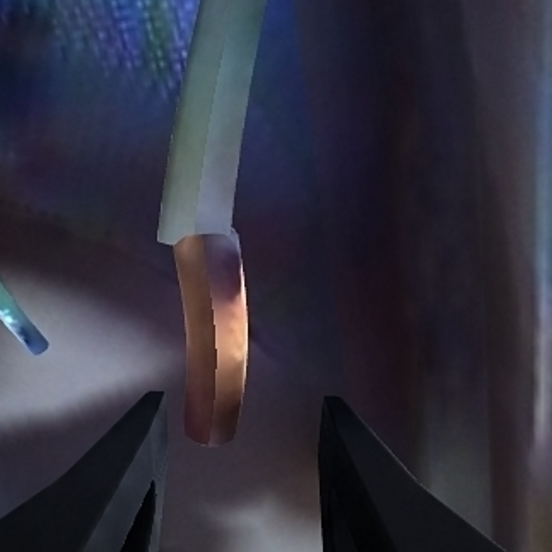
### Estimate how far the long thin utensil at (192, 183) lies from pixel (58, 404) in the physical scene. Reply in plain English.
The 3D distance between pixel (58, 404) and the long thin utensil at (192, 183) comes to 0.074 m.

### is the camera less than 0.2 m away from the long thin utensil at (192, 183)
Yes

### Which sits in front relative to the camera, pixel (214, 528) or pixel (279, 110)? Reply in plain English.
Pixel (214, 528) and pixel (279, 110) differ in depth, and the closer of them is pixel (279, 110).

